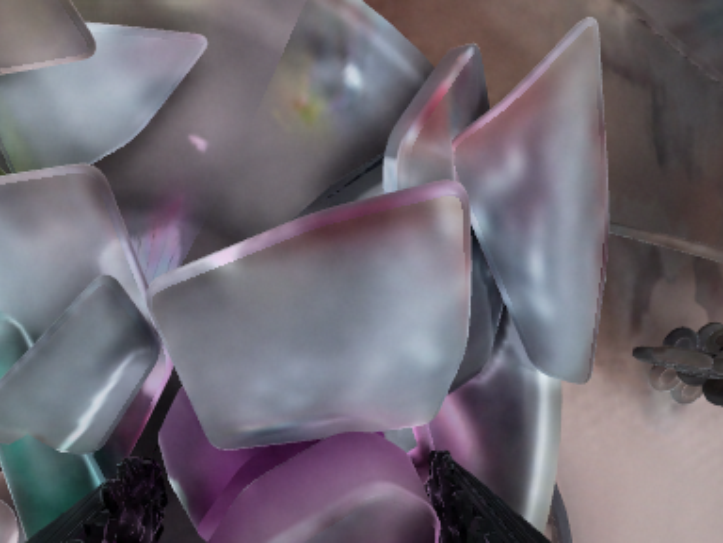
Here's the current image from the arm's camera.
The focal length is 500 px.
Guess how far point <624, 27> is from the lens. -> 0.176m
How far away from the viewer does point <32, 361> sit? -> 0.072m
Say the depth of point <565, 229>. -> 0.080m
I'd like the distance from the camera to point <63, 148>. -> 0.086m
